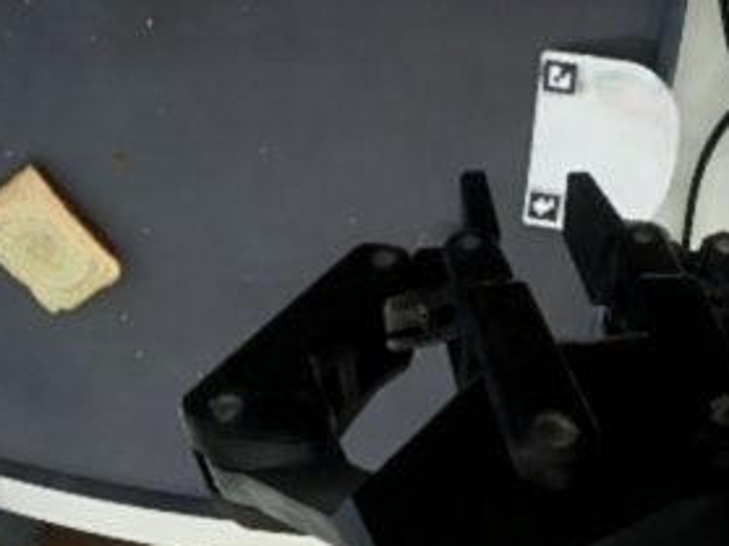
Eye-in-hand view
Need to know the nearer one: the bread slice near [48, 262] or the spot at pixel [576, 440]. Answer in a sentence.
=> The spot at pixel [576, 440] is nearer.
Please compute the straight-line distance between the bread slice near [48, 262] and the spot at pixel [552, 432]. Tell me briefly.
=> Looks like 439 mm.
Please tell me the depth of the spot at pixel [435, 406] as seen from the camera. Tell me briefly.
=> 496 mm from the camera.
